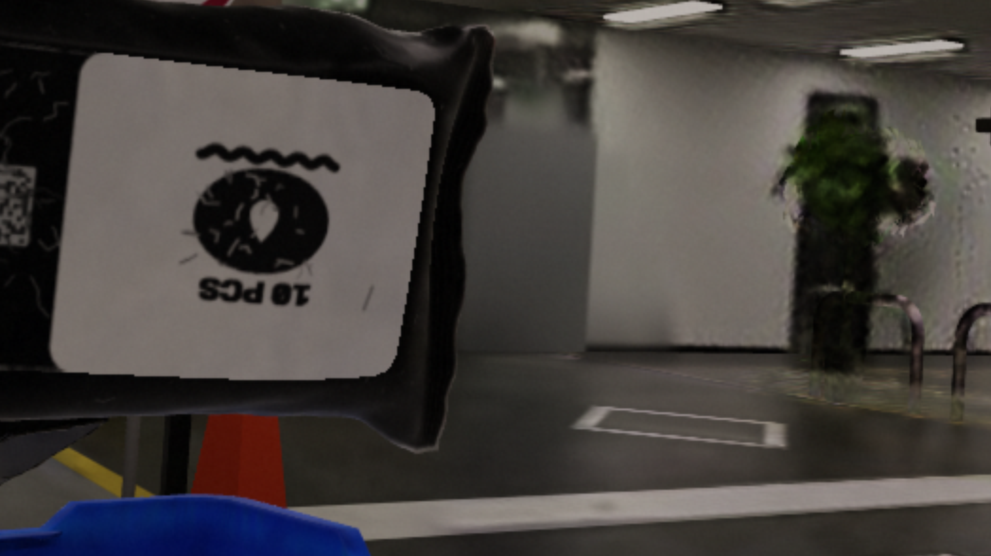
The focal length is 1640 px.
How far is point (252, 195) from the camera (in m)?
0.285
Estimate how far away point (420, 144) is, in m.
0.305
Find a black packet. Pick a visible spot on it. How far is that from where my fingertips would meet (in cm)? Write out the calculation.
Where the fingertips would meet: at (7, 231), depth ≈ 19.0 cm
Black packet: at (241, 159), depth ≈ 28.4 cm
Ahead = object depth - fingertip depth = 28.4 - 19.0 = 9.4 cm
Right of the fingertips ≈ -0.1 cm
Down from the fingertips ≈ -1.0 cm
Distance = √(ahead² + right² + down²) = √(9.4² + (-0.1)² + (-1.0)²) = 9.5 cm
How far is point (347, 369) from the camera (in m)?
0.301
